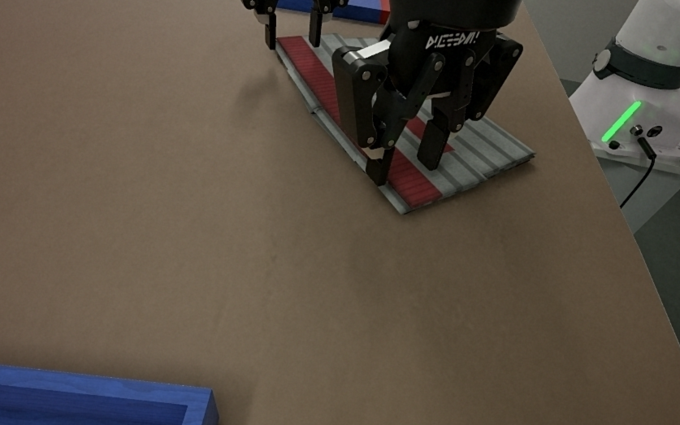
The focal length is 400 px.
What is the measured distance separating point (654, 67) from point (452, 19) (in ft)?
1.924

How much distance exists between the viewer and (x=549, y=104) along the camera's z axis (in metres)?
0.503

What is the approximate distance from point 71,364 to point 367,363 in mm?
161

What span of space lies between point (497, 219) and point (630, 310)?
11.4cm

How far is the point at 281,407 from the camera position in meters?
0.209

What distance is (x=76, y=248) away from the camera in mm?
261

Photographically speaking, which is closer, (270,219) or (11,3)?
(270,219)

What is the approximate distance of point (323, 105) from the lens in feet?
1.316

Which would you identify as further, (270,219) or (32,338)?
(270,219)

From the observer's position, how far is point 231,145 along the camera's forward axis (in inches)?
14.11

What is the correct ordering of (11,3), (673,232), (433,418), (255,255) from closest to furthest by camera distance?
1. (433,418)
2. (255,255)
3. (11,3)
4. (673,232)

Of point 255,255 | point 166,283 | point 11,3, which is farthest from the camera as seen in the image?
point 11,3

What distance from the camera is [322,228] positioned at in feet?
0.994

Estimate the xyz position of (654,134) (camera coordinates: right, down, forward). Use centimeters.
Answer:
(53.5, -13.2, 67.8)

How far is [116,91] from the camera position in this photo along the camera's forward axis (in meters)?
0.392

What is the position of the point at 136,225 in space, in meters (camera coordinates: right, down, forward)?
(-0.144, 0.010, 0.281)

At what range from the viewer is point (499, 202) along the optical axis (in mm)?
354

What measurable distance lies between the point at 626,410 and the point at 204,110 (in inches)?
15.96

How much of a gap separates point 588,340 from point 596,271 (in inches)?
2.77

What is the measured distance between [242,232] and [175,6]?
42.1 centimetres

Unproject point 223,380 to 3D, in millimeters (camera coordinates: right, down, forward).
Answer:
(-64, 92, 215)

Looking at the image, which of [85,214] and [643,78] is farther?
[643,78]

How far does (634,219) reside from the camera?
0.763 meters
